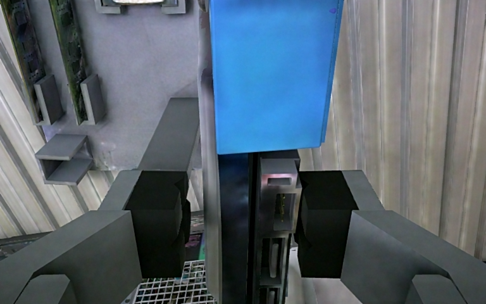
Input: How far ahead along the tool axis is the ram stick @ <28, 52> from the TCP?
Output: 0.204 m.
Input: What's the horizontal offset of the ram stick @ <28, 52> from the tool tip in this view?
Output: Left: 0.159 m.
